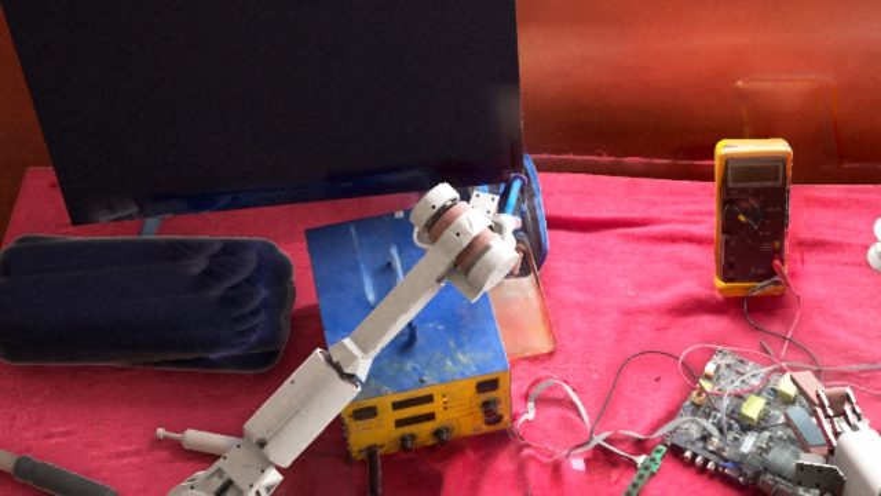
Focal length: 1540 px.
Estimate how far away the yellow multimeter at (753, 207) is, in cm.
182.4
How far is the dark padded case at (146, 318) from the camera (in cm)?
183.6
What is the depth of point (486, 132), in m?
1.83
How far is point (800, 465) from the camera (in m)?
1.38
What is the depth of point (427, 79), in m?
1.77
